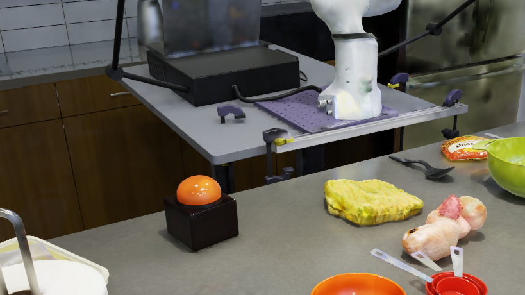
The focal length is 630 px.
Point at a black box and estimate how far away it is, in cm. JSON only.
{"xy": [200, 202], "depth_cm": 112.9}
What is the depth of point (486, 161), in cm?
150.5
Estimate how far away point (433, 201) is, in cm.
130.9
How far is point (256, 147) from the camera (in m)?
1.559
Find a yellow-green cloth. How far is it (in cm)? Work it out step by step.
Location: (386, 205)
Edge pixels: (325, 202), (422, 202)
Apparent size = 422 − 325 = 97 px
Real size ≈ 19.5 cm
Distance from the camera = focal length × real size ÷ apparent size = 630 × 19.5 ÷ 97 = 126.6 cm
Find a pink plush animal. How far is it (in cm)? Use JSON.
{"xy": [442, 231], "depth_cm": 104.8}
